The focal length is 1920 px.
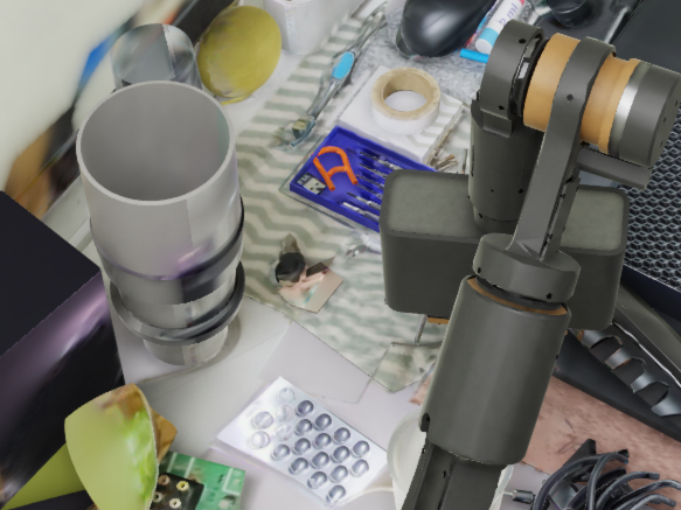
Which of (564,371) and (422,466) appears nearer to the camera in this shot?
(422,466)

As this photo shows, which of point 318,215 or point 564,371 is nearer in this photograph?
point 564,371

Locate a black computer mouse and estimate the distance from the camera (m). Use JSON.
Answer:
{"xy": [442, 8], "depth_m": 1.540}

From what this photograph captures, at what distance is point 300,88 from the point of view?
5.023ft

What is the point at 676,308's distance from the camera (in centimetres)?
136.9

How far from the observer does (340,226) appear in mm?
1453

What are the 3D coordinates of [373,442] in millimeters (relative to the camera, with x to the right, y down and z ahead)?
(23, 132, 1345)

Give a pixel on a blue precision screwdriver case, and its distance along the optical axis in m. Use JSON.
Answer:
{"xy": [346, 135], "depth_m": 1.496}

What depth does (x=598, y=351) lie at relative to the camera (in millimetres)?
1334

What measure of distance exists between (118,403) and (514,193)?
341mm

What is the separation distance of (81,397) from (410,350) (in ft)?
0.796

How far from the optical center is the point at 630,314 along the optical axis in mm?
1325

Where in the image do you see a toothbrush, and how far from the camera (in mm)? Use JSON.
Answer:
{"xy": [339, 71], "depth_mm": 1522}

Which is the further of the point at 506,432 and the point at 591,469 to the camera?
the point at 591,469

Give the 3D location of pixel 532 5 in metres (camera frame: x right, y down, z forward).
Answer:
(0.158, -0.206, 1.575)

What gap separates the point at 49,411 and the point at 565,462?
1.166ft

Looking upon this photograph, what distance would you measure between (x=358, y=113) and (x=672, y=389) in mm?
361

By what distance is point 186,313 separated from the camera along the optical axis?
4.277ft

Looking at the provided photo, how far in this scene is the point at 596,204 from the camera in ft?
3.653

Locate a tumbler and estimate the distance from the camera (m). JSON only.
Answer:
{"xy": [134, 153], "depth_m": 1.288}

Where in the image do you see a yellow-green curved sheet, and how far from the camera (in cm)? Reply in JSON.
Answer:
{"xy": [118, 423], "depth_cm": 125.8}

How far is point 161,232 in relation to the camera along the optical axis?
3.973 feet
